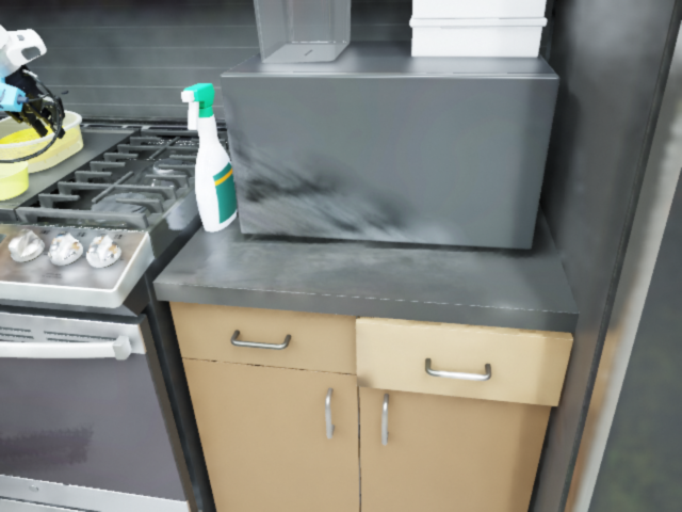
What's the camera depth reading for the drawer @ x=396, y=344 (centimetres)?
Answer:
89.3
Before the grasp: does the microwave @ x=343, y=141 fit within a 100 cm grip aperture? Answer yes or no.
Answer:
yes
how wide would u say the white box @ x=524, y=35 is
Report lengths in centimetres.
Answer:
6.3
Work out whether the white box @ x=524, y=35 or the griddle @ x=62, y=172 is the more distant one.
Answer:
griddle
